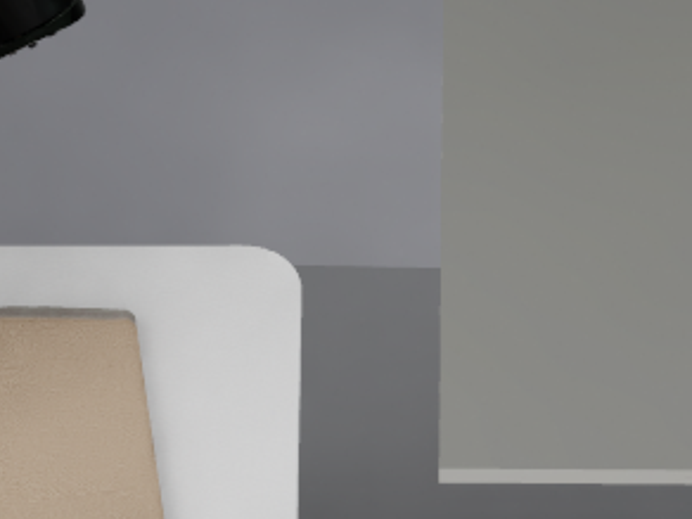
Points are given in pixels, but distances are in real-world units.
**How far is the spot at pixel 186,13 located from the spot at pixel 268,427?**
1.41 meters.

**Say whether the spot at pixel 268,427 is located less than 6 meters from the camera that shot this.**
Yep.

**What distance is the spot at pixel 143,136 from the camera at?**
5.86 meters.

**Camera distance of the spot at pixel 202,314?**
4.65 meters.

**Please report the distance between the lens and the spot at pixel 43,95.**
5.89 meters.

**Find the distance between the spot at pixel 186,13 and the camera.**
5.96 meters.

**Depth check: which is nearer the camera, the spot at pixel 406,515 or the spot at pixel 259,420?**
The spot at pixel 259,420.

